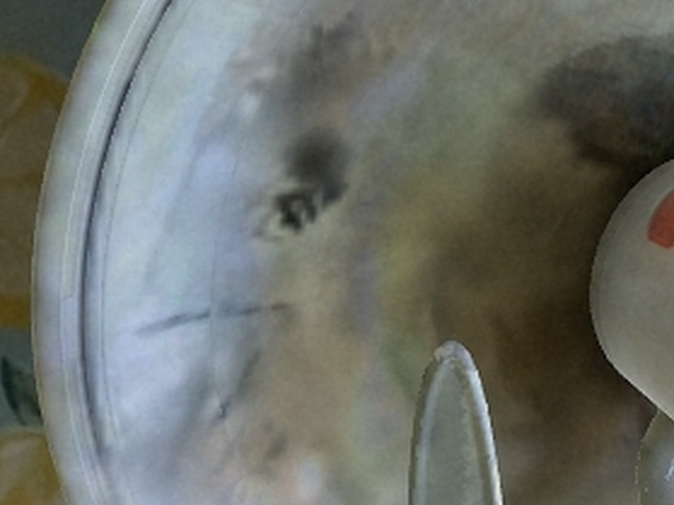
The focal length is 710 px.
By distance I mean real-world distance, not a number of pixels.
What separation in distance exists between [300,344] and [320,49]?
0.251ft

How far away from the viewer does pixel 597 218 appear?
198 mm

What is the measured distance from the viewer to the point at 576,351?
0.208m

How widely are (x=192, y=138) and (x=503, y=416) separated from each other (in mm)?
127

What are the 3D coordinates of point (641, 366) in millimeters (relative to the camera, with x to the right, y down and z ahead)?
(81, 30, 176)

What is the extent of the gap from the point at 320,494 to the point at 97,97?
0.127 meters

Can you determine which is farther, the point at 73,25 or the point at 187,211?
the point at 73,25

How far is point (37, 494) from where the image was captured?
0.705 ft

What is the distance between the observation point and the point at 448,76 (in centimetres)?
18.1

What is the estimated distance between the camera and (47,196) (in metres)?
0.123

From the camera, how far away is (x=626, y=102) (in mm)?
190

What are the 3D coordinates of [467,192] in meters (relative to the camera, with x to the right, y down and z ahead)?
(0.035, -0.017, 0.192)

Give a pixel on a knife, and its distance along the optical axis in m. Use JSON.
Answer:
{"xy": [465, 477], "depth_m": 0.092}

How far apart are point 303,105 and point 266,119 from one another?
0.034 ft

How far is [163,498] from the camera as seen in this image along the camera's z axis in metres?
0.156

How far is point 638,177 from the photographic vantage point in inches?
7.73
